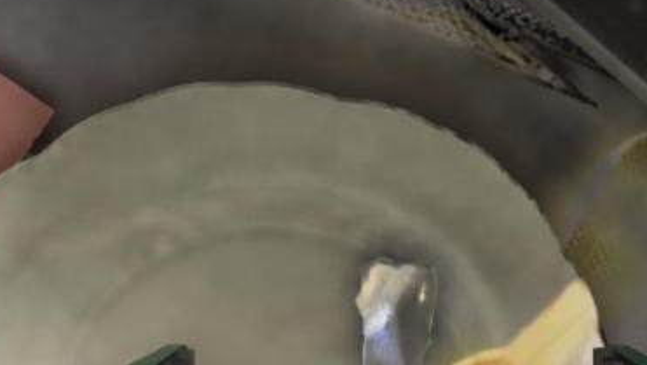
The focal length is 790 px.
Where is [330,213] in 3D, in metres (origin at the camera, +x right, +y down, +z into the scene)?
(0.002, 0.010, 0.262)

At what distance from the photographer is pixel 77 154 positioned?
0.24 meters

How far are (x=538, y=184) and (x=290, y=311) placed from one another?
0.10m

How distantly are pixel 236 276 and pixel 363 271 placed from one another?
0.141 ft

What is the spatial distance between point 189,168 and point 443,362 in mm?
113

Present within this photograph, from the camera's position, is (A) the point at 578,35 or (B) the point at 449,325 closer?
(A) the point at 578,35

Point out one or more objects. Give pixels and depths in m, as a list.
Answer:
- crumpled scrap (386,283): 0.260 m

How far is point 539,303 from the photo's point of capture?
26.4 centimetres

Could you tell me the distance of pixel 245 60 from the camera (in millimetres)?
263

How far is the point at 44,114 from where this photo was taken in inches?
10.25

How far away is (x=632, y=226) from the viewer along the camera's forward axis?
28.2 cm

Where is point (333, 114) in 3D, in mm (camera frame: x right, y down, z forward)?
(3, -21, 245)

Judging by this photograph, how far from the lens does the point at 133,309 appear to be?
0.27m

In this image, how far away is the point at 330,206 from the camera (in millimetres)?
260

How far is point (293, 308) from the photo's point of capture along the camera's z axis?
27.5 centimetres

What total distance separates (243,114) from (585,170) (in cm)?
12.3

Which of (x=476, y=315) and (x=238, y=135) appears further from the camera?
(x=476, y=315)

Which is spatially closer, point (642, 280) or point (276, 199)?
point (276, 199)
